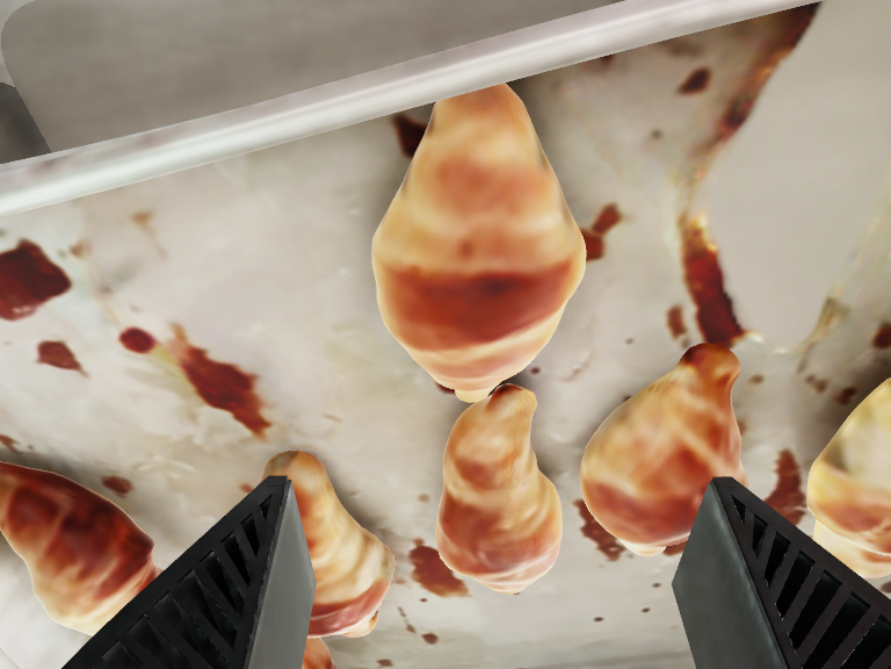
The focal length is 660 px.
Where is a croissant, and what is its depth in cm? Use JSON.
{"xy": [471, 239], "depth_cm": 13.0}
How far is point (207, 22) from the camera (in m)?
0.19
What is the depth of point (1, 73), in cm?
19.5
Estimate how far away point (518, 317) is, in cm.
13.8
